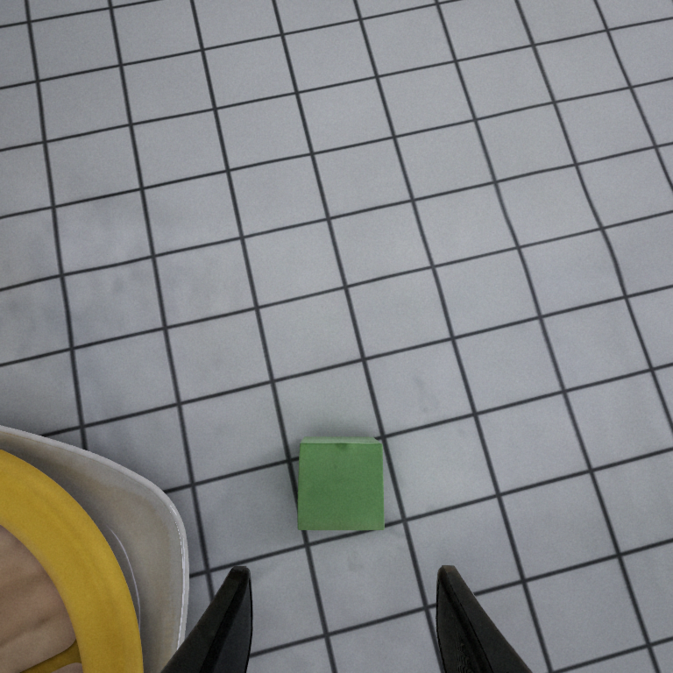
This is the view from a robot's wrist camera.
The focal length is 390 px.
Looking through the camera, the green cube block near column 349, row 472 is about 16 cm away.
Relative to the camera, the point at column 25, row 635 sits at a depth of 15 cm.
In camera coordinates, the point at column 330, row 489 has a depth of 16 cm.
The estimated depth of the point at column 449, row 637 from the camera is 11 cm.
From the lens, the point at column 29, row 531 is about 15 cm away.
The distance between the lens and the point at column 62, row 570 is 15 cm.
